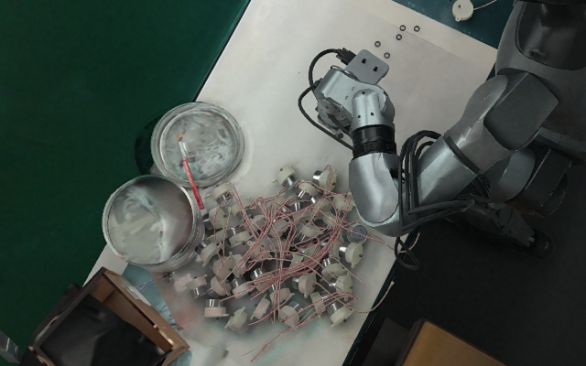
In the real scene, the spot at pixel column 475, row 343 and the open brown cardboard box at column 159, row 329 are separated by 3.2 feet, point to point.
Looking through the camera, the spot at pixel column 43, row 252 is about 5.2 feet away.
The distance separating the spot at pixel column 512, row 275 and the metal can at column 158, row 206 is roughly 3.3 feet.
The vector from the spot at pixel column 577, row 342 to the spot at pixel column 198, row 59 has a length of 3.6 feet.
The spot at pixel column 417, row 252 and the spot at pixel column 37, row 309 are 3.2 feet apart.
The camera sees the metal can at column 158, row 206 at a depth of 5.0 feet.
